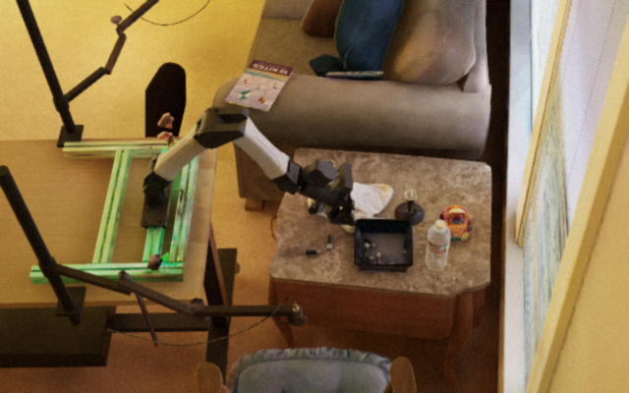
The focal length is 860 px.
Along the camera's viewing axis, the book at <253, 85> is 2.87 m out.
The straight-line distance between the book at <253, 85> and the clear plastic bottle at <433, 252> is 0.86 m.
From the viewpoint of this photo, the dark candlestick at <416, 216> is 2.66 m away.
